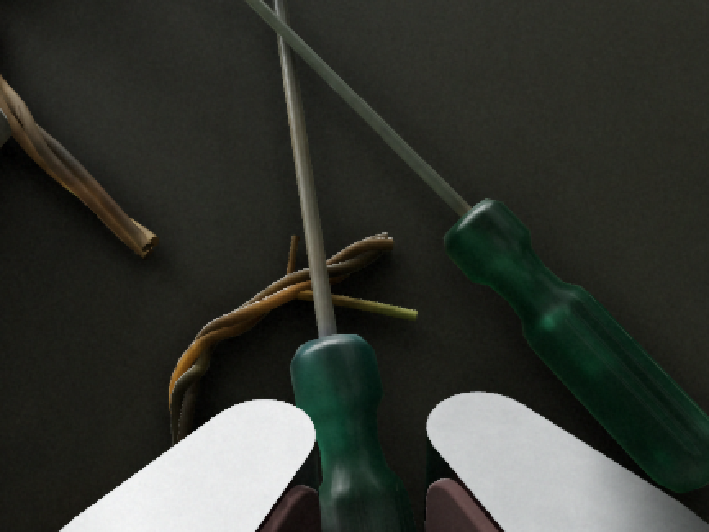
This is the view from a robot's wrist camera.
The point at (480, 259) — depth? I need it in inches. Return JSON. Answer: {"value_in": 7.3}
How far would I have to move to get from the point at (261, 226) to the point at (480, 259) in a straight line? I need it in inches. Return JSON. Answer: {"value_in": 2.5}
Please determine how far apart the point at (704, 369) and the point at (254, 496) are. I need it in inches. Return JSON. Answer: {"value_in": 5.2}
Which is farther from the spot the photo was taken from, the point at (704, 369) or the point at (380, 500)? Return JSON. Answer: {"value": "point at (704, 369)"}
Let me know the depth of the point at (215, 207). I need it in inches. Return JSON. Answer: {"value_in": 8.5}
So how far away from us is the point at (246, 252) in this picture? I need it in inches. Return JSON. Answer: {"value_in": 8.3}
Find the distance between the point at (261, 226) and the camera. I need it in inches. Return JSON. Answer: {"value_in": 8.4}
